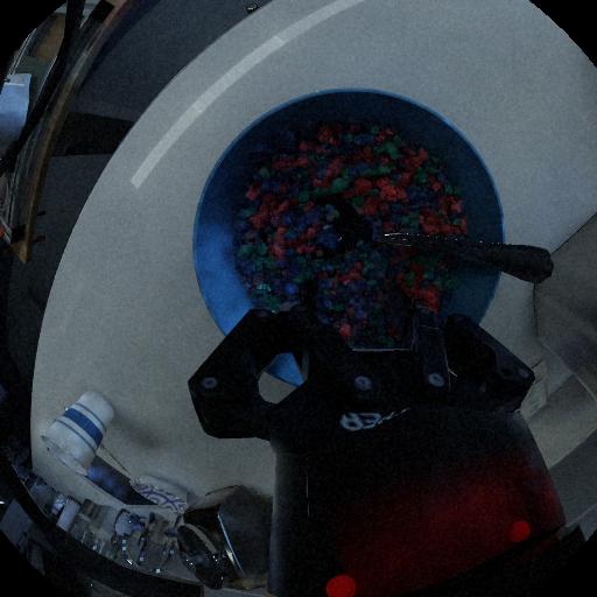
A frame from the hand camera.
Question: From the point at (x=483, y=215), how far is the dark metal spoon @ (x=526, y=261)? (in cm)
Answer: 3.8

Question: Depth-wise, which is further back, the dark metal spoon @ (x=526, y=261) or the point at (x=556, y=392)?
Answer: point at (x=556, y=392)

Question: Range to the blue bowl @ (x=227, y=294)? (in cm)
Answer: 15.4

Question: How much distance lies between the point at (x=162, y=185) and the blue bowl @ (x=227, y=294), point to point? (in cm)
Answer: 11.1

Question: Which is further into the scene, the point at (x=296, y=40) or the point at (x=118, y=313)?
Answer: point at (x=118, y=313)

Question: Please report the distance between the lens and the point at (x=483, y=215). (in cm)
Answer: 12.0

Question: How far off is the point at (x=578, y=364) from whoever took this picture? (in cm)
Answer: 13.3

Question: Is the point at (x=162, y=185) at a shallower depth than the point at (x=56, y=246)?
Answer: yes

